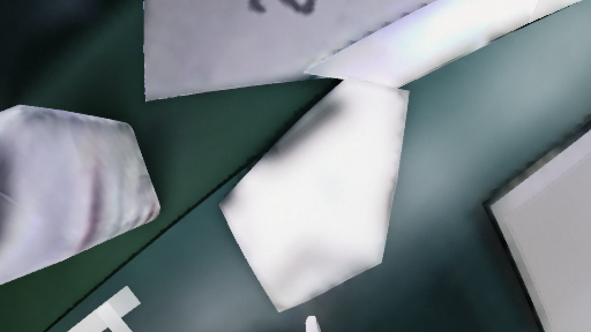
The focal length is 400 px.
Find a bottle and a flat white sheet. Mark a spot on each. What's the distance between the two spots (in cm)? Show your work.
Bottle: pixel (57, 179), depth ≈ 10.5 cm
Flat white sheet: pixel (319, 183), depth ≈ 16.1 cm
Offset across the image ≈ 8.2 cm
Depth offset = 16.1 − 10.5 = 5.6 cm
Total distance = √(offset across the image² + depth offset²) = √(8.2² + 5.6²) = 9.9 cm
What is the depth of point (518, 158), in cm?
16.6
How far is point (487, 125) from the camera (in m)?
0.166
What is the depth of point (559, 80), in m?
0.163
